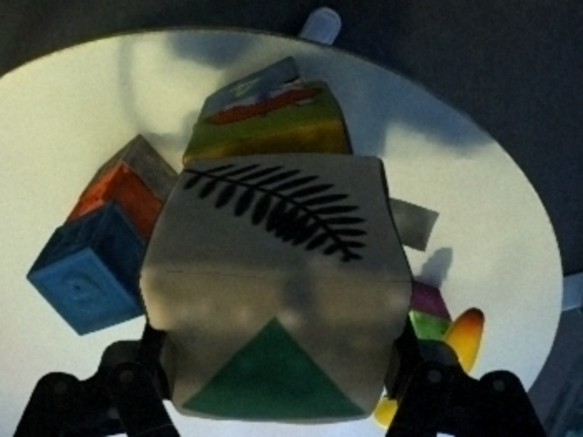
Query: I'd like the distance from the camera to the grey block at (133,155). (in millimetres)
Result: Approximately 327 mm
Query: In this picture, how far from the camera is the point at (349,359), in millimetres?
Result: Approximately 126 mm
Query: need distance the point at (502,321) to the dark blue block at (75,281)
(in millimetres)
Result: Approximately 489 mm
Query: Give an estimate of the distance between the point at (258,165) and the grey block at (133,155). (in millimetres)
Result: Approximately 197 mm
Query: What is the Euclidean distance between the point at (301,343) and the point at (349,359), in millimetres?
Result: Approximately 16 mm
Query: Estimate how far from the lens the point at (545,92) is. (in millimetres)
Result: Approximately 1096 mm
Query: What's the depth to the point at (258,165), in millimetres?
Result: Approximately 167 mm
